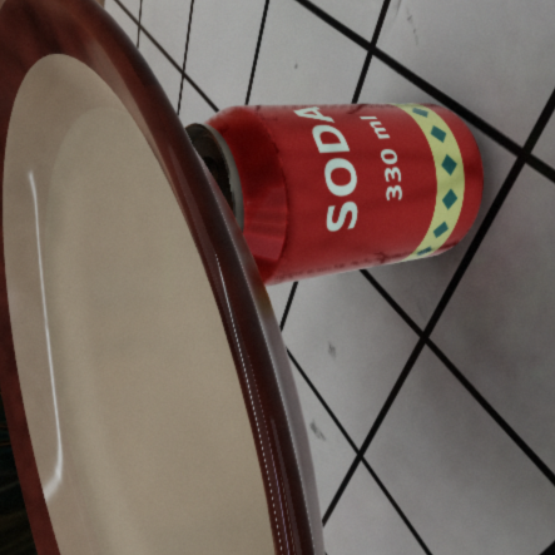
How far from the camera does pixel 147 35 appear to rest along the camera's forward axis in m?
0.522

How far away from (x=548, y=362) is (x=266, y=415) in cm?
20.3

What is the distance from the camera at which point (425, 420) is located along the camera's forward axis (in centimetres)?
30.1

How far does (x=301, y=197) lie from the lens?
19.4 cm

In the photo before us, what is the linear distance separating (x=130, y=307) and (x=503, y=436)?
0.608ft

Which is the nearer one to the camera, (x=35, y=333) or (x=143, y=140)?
(x=143, y=140)

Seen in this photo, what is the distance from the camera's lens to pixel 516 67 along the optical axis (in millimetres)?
228

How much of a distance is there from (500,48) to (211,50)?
0.247 meters

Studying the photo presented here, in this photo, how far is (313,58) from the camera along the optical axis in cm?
33.0

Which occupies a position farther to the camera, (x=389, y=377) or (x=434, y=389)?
(x=389, y=377)

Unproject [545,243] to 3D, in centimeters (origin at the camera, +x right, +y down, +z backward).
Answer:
(10.1, -1.3, -22.9)

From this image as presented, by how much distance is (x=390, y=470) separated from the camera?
0.331 metres

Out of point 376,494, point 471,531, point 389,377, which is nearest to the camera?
point 471,531

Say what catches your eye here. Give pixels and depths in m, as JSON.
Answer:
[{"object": "round plate", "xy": [172, 504], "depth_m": 0.144}]

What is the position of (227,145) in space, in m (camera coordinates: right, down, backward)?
(-0.016, -0.042, -0.192)

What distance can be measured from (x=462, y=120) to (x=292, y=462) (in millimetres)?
209

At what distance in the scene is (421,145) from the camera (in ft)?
0.732

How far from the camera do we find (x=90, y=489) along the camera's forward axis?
209mm
